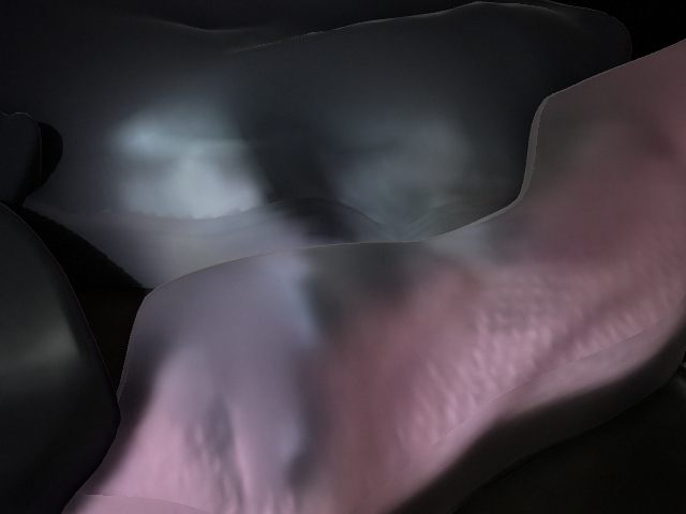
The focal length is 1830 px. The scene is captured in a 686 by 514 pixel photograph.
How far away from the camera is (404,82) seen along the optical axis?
0.470 m

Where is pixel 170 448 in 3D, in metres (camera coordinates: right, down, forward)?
(-0.036, 0.040, 0.380)

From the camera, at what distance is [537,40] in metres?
0.485

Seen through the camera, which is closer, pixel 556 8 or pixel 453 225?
pixel 453 225

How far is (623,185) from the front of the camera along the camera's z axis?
0.437 meters

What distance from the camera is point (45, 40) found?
1.556 feet

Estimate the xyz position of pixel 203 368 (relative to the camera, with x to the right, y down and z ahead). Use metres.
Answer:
(-0.029, 0.023, 0.378)

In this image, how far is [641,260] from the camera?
426 mm

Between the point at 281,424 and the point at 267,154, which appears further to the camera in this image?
the point at 267,154

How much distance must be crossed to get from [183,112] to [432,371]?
0.105 m

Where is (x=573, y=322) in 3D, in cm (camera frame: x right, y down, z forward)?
(5.2, 1.5, 41.1)

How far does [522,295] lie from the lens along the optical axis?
40.9 centimetres

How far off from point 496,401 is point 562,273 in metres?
0.035

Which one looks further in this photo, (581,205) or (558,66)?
(558,66)

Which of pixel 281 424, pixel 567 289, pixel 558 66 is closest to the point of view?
pixel 281 424

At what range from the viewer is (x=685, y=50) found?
469mm

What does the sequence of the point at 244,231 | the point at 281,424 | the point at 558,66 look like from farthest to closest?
the point at 558,66 → the point at 244,231 → the point at 281,424

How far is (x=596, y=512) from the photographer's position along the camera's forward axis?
1.368 feet

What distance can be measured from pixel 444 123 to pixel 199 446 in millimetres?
130

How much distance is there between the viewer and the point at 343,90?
1.526 ft

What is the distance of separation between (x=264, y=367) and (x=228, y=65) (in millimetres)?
110

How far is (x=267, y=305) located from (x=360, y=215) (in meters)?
0.076

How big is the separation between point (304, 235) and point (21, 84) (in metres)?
0.084
